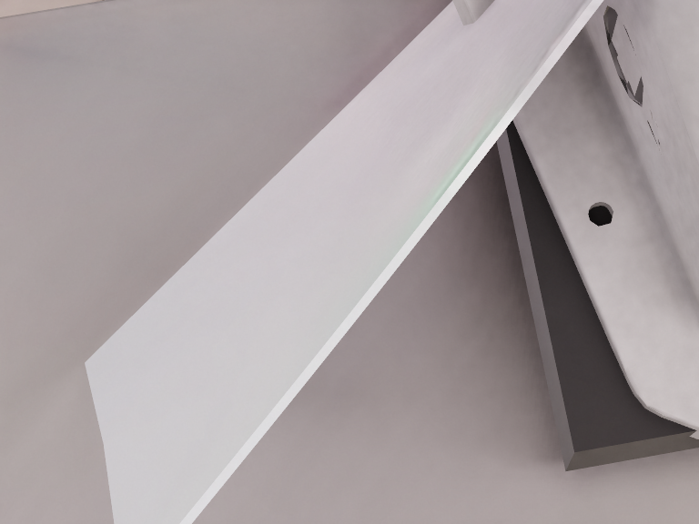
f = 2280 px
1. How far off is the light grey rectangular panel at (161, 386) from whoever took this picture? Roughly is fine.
52cm.
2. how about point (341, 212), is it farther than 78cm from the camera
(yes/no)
No.
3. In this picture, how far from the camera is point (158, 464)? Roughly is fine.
48cm.
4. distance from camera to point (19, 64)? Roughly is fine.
59cm.
